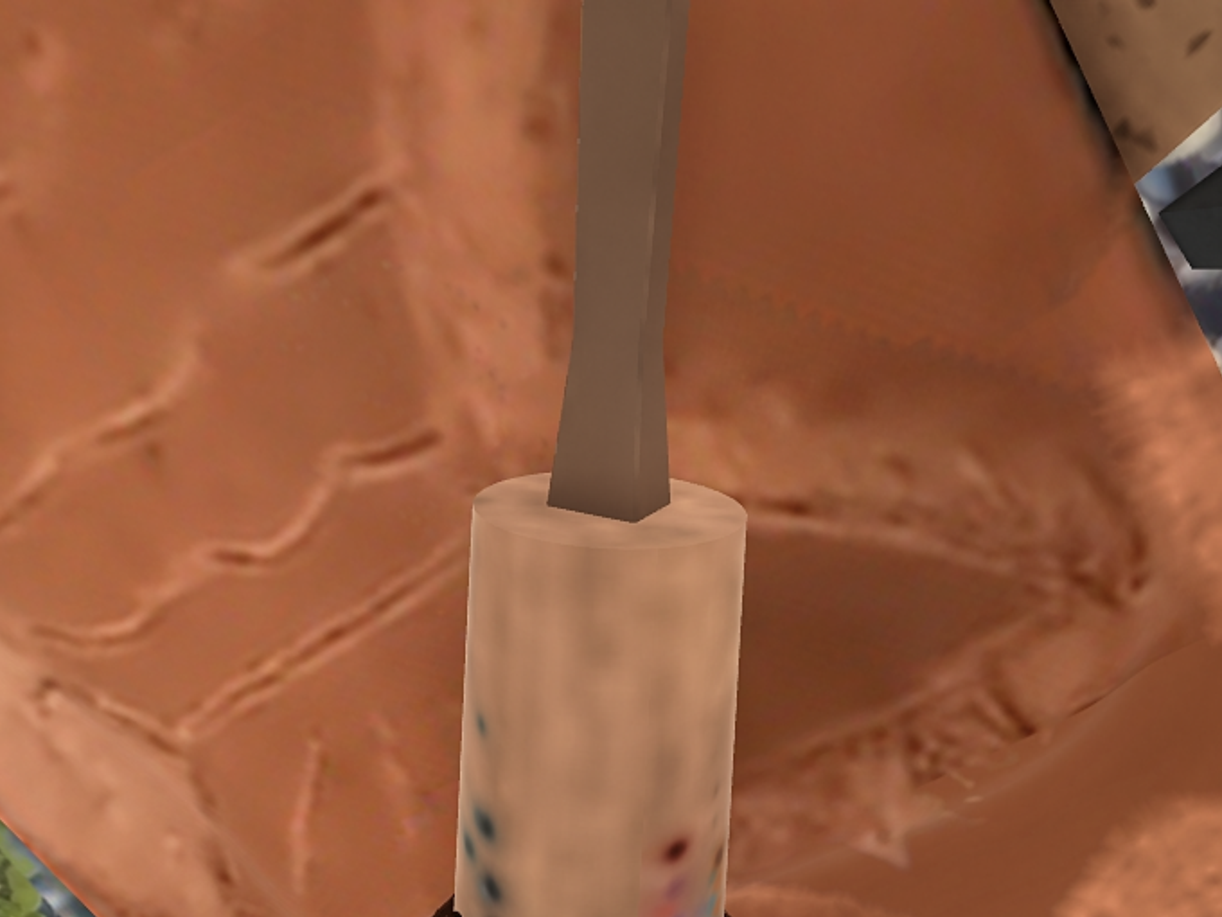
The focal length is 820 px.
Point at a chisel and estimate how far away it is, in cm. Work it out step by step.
Pixel: (592, 819)
Opposite edges: (472, 512), (745, 525)
Size in the image = √((745 − 472)² + (525 − 512)²) = 273 px
Actual size ≈ 2.1 cm
Depth = focal length × actual size ÷ size in the image = 820 × 2.1 ÷ 273 = 6.3 cm
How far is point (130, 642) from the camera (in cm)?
11.2
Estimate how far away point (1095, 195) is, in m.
0.092
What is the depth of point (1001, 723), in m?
0.112
